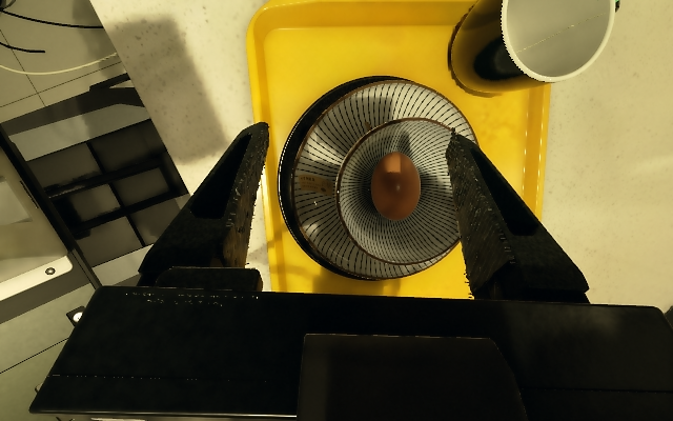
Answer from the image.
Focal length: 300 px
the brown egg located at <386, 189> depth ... 0.244 m
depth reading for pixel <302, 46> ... 0.279 m
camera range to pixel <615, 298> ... 0.387 m
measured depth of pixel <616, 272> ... 0.379 m
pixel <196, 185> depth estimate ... 0.293 m
